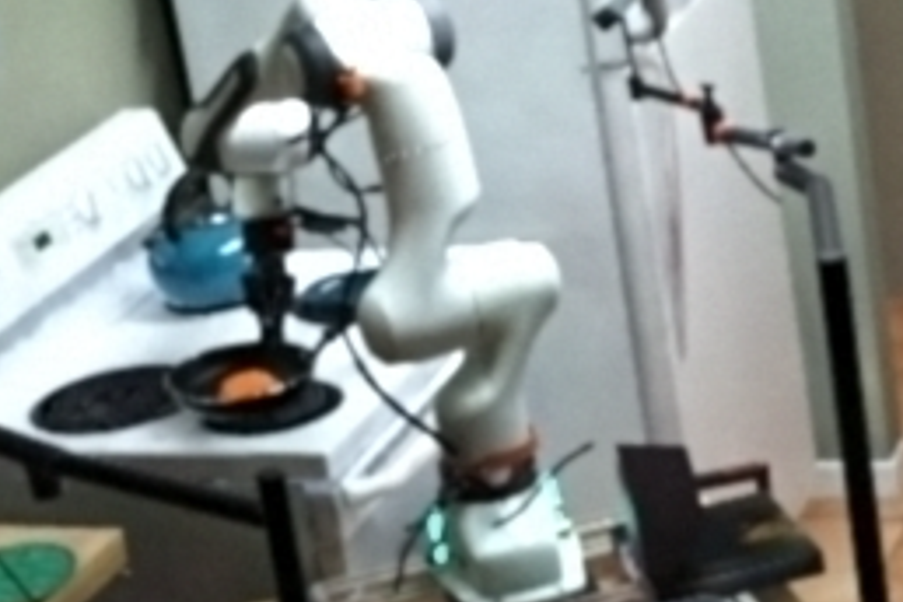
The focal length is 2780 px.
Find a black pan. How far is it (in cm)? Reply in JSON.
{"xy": [204, 400], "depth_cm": 362.7}
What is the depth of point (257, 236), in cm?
377.2
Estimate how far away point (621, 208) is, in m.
4.288
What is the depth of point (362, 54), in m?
3.296
